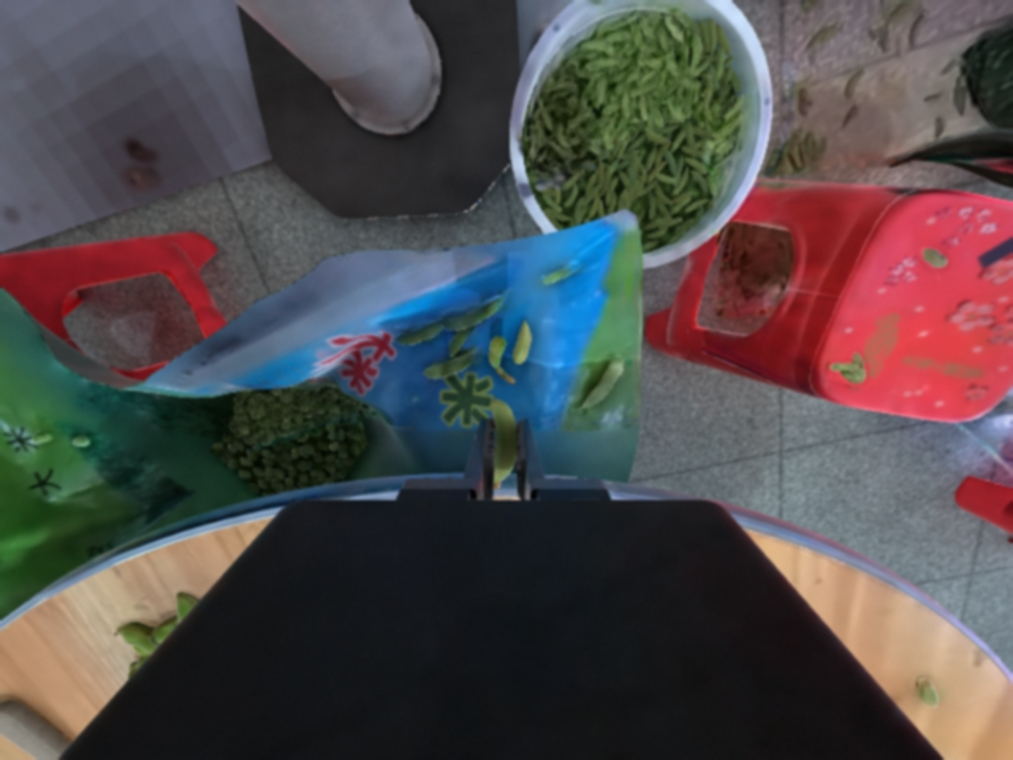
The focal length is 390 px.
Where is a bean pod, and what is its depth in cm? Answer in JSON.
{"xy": [507, 456], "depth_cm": 19.9}
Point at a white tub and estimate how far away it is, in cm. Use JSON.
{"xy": [755, 67], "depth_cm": 59.8}
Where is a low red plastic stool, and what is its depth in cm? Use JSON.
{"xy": [853, 273], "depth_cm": 49.4}
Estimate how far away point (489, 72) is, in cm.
74.9
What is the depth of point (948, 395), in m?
0.538
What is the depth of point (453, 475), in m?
0.259
